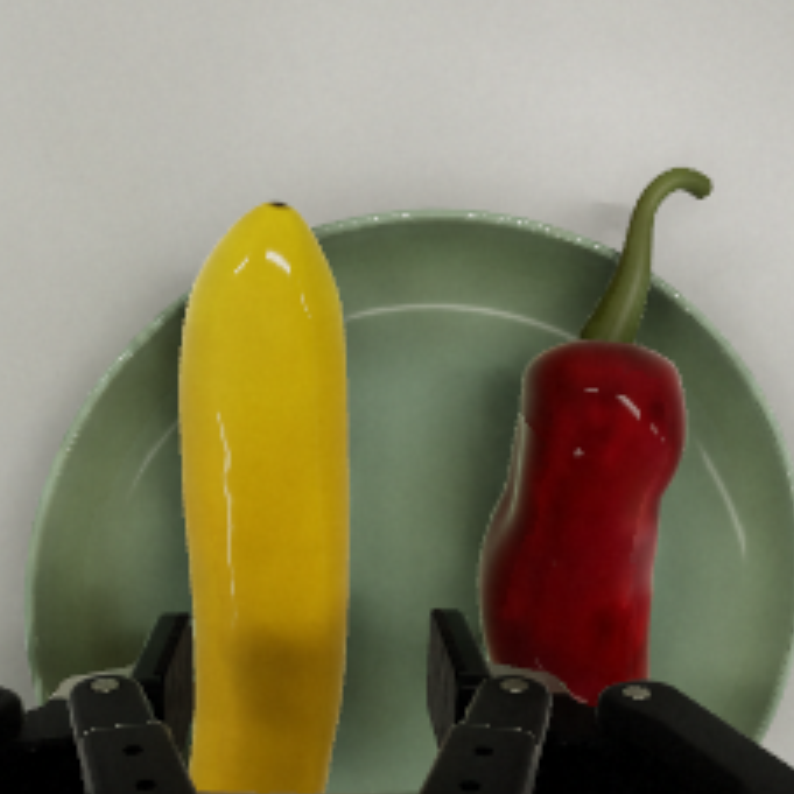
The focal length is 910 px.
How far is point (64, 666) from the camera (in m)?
0.218
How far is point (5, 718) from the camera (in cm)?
12.7
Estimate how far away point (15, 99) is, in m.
0.205
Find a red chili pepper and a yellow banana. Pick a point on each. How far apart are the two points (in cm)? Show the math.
Red chili pepper: at (627, 417), depth ≈ 17.4 cm
Yellow banana: at (274, 526), depth ≈ 18.7 cm
Offset across the image ≈ 7.4 cm
Depth offset = 18.7 - 17.4 = 1.3 cm
Distance = √(offset across the image² + depth offset²) = √(7.4² + 1.3²) = 7.5 cm
